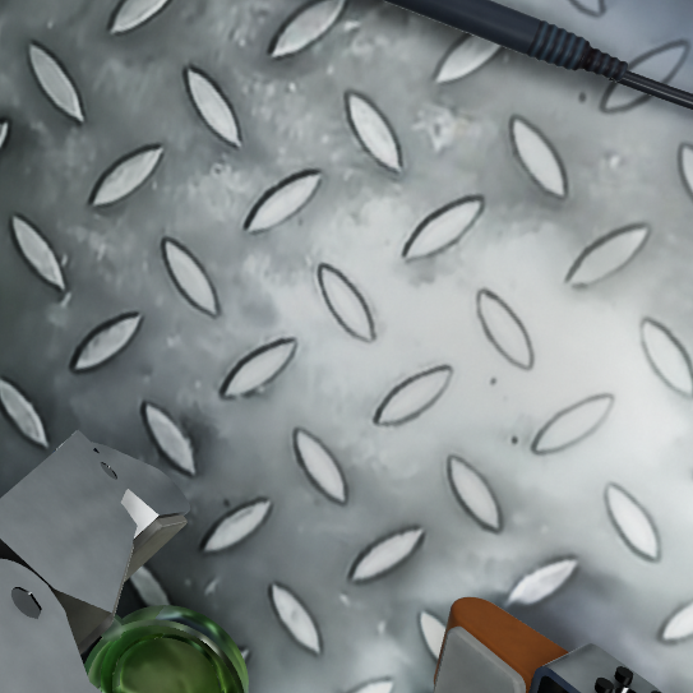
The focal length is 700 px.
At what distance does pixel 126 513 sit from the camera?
0.459 ft

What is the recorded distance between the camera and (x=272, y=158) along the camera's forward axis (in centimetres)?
19.6

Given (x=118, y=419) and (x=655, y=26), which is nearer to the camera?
(x=655, y=26)

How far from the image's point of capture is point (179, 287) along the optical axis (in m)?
0.202

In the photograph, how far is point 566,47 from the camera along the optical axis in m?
0.179

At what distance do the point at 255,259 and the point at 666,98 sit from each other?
0.120 m

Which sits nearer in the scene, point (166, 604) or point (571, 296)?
point (571, 296)

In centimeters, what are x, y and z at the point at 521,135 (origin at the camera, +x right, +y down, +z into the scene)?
(4.8, -5.8, 19.1)

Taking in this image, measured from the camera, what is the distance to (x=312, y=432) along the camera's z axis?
0.207 meters

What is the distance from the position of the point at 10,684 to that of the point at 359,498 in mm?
141

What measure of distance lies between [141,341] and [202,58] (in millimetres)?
83

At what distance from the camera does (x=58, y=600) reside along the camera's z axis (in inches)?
3.83

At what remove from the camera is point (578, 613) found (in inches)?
8.31

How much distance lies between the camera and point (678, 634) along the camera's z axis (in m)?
0.210

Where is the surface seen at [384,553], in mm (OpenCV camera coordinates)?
(11, 62, 211)

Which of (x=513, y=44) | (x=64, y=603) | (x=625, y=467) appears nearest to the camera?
(x=64, y=603)

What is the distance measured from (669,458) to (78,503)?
0.161 meters
